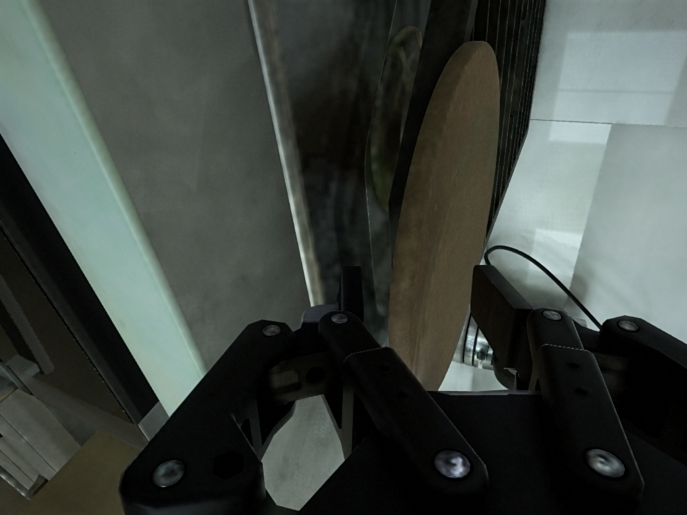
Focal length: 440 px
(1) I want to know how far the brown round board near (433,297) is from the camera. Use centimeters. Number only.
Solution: 19.7
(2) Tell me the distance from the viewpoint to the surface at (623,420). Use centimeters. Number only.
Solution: 12.1
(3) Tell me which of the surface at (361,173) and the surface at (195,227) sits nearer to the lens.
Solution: surface at (195,227)
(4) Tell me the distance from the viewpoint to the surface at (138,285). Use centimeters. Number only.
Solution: 13.1
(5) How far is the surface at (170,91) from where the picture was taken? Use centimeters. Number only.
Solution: 11.7
